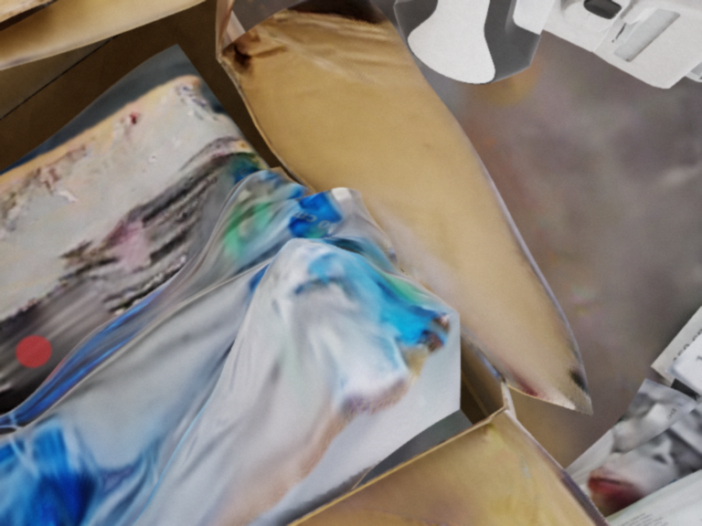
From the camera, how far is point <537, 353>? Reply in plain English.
Point <537, 353> appears at a camera distance of 5.8 feet.
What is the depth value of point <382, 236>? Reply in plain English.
Along the camera's viewing axis, point <382, 236> is 5.6 feet out.
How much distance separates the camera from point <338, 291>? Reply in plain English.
In this image, the depth of point <338, 291> is roughly 5.3 feet.
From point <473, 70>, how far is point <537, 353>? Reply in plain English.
The distance separating point <473, 70> and point <537, 353> is roughly 1.0 feet.
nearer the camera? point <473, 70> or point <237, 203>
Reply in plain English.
The nearer to the camera, of point <473, 70> and point <237, 203>, is point <473, 70>.
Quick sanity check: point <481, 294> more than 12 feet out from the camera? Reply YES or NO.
NO
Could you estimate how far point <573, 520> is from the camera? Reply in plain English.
The camera sees point <573, 520> at a depth of 5.3 feet.
